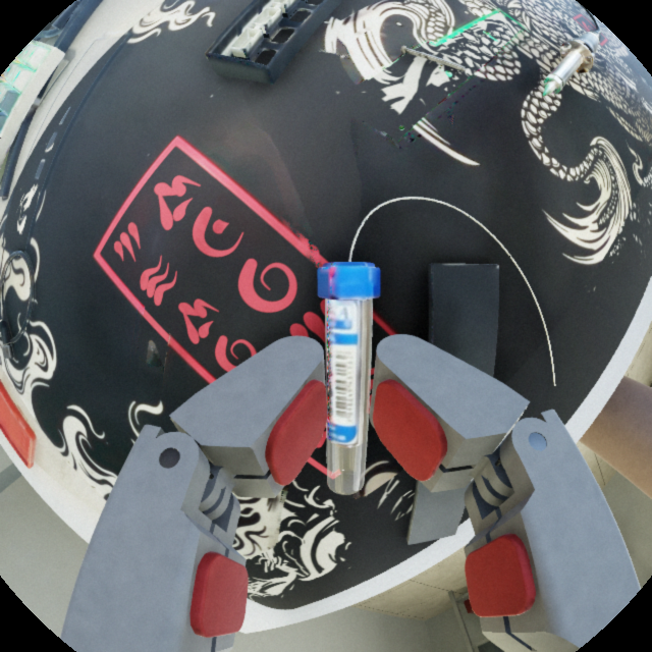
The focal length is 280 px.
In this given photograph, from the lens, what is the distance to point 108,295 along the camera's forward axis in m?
0.113

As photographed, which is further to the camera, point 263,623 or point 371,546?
point 263,623

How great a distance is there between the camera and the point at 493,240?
0.359 feet

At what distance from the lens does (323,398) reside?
0.292ft

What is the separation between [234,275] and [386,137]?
0.291ft

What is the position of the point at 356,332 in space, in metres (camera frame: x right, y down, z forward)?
(0.010, 0.002, 0.097)

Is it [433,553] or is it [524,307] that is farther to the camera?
[433,553]

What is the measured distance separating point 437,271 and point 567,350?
10.1cm

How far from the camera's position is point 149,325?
0.380 feet

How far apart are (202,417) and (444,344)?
9.5 cm

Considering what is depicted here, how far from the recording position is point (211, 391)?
76 mm

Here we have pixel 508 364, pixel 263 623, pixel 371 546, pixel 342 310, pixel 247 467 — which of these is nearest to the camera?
pixel 247 467

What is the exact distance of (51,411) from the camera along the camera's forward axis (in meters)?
0.126

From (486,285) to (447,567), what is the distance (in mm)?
1962

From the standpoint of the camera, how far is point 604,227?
106mm

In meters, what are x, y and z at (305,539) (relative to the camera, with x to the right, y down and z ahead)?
(-0.013, 0.132, 0.141)

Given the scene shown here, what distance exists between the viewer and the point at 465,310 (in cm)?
10.9

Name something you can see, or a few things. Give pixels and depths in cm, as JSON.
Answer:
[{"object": "red plastic case", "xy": [29, 447], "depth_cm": 12.9}, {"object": "clear solder tube", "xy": [356, 401], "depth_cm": 10.2}, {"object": "long black tray", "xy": [228, 50], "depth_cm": 8.3}]
